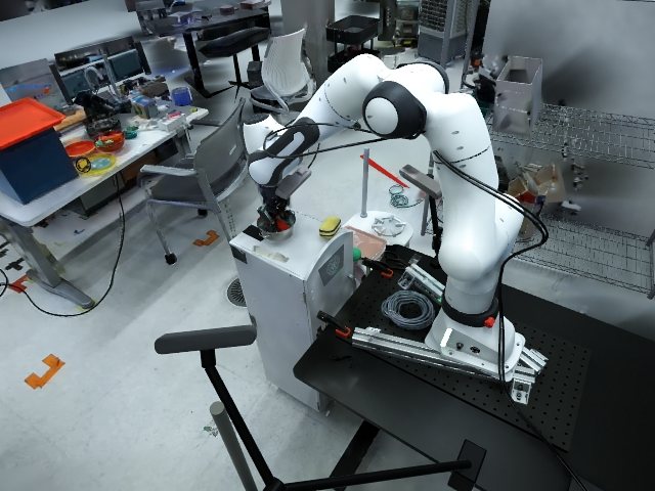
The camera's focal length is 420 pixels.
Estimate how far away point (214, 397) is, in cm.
186.7
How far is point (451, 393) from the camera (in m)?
1.05
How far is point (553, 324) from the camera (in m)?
1.20
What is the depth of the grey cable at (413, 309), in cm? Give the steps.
True span ≈ 15.1 cm
Edge pixels: (380, 309), (433, 309)
Span in the image = 433 − 380 = 53 px
Distance = focal length × true span ÷ span in the image = 420 × 15.1 ÷ 53 = 119.7 cm
